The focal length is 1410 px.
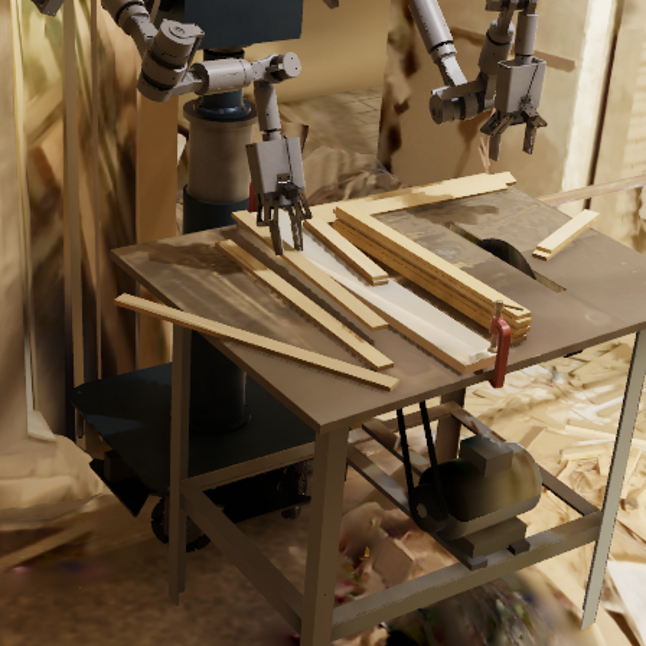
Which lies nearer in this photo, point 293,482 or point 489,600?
point 489,600

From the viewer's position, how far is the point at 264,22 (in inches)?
112.26

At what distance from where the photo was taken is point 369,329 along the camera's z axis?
242.5 cm

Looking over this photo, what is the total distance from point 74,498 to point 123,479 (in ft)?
0.442

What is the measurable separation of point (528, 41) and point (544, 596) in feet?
3.951

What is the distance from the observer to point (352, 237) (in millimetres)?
2808

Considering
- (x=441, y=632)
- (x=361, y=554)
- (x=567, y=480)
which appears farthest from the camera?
(x=567, y=480)

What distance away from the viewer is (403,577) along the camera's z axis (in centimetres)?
313.7

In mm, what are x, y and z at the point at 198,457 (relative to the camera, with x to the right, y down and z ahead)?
(-278, 301, 3149)

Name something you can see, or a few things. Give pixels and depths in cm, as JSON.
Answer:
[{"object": "short offcut", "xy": [547, 247], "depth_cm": 281.5}, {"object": "strip", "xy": [335, 287], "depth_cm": 254.2}]

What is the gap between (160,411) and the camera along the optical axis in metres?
3.313

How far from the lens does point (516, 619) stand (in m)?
3.048

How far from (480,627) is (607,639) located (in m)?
0.281

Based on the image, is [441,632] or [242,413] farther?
[242,413]

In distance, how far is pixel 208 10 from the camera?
2769 mm

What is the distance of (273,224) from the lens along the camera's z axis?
8.635 ft

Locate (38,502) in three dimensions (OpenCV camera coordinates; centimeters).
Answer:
(-65.9, 41.5, 326.1)

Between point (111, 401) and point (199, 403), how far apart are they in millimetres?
249
